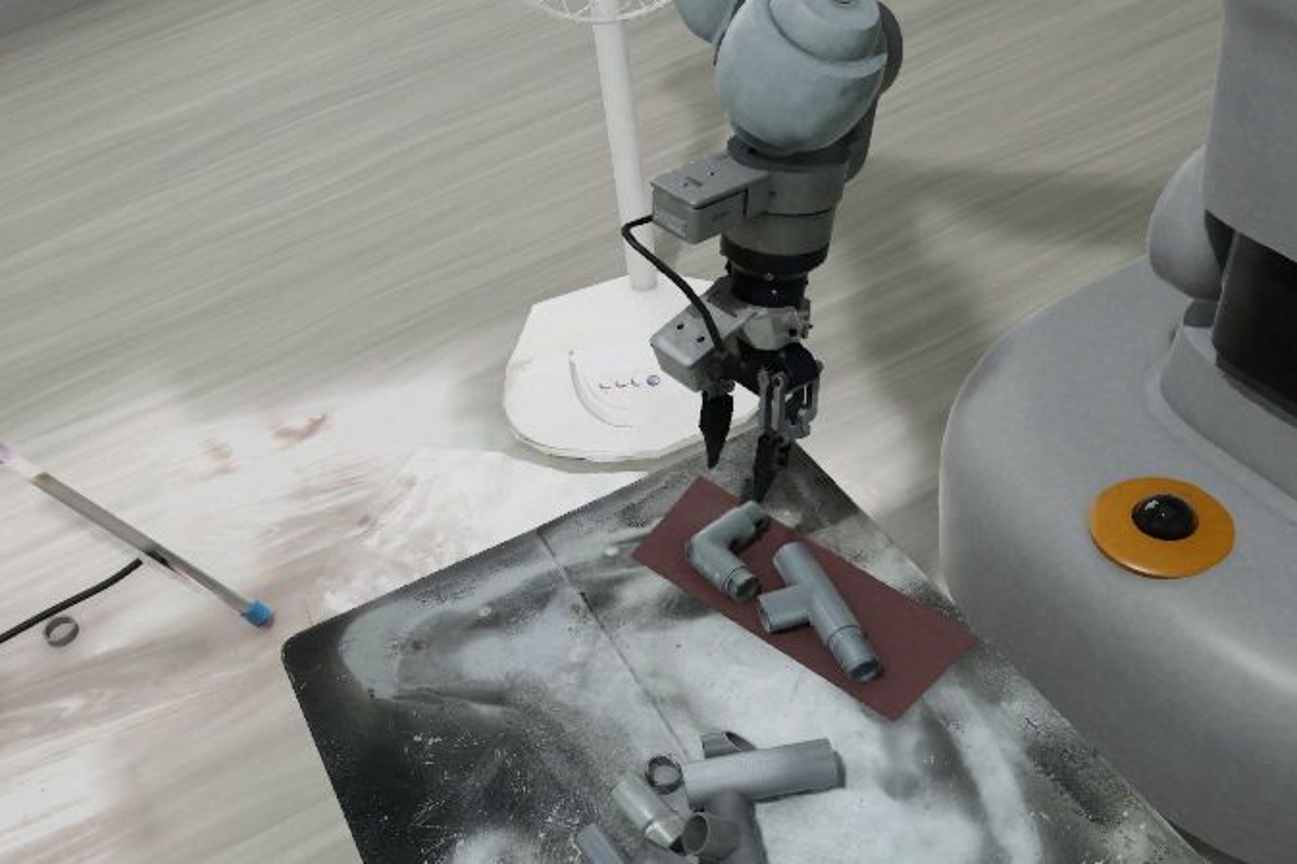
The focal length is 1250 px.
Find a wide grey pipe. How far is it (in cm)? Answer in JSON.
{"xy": [786, 766], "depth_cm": 80.2}
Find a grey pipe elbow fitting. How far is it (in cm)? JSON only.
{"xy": [718, 559], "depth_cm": 93.2}
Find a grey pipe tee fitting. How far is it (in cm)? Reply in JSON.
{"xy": [720, 830], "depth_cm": 76.7}
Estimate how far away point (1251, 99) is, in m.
0.717
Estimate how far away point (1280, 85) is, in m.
0.694
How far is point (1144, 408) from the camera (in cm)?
98.1
